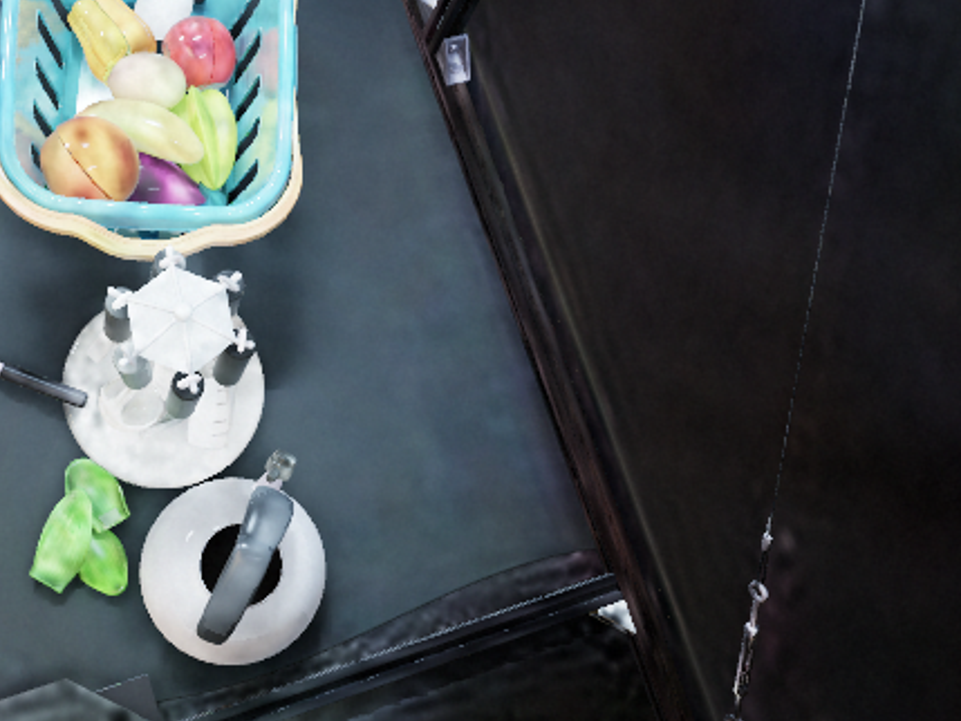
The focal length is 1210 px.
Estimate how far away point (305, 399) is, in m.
0.867
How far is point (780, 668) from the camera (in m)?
0.731
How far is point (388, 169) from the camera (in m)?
0.919
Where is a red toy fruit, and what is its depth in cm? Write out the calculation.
Position in the image: (184, 39)
Opposite edges: (181, 19), (223, 87)
Size in pixels = sqrt((223 - 181)**2 + (87 - 19)**2) = 80 px
Physical size ~ 5.5 cm
Depth = focal length * physical size / size in pixels = 1210 * 5.5 / 80 = 83.2 cm
